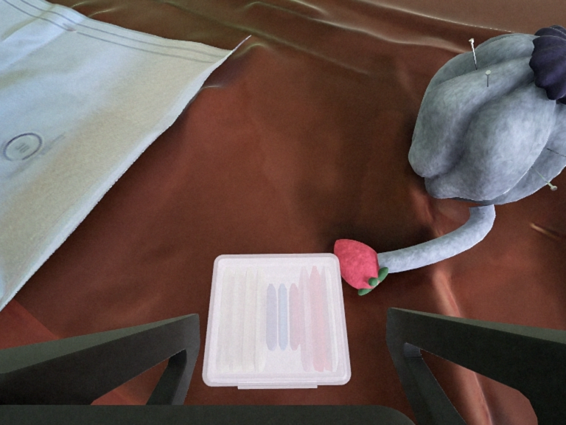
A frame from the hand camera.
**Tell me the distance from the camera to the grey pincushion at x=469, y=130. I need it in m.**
Roughly 0.126 metres from the viewpoint.

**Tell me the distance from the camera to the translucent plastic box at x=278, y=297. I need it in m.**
Roughly 0.114 metres from the viewpoint.

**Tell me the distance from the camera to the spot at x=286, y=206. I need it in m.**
Roughly 0.174 metres from the viewpoint.

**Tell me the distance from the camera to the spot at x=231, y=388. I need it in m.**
Roughly 0.130 metres from the viewpoint.

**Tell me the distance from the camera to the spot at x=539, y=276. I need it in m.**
Roughly 0.152 metres from the viewpoint.

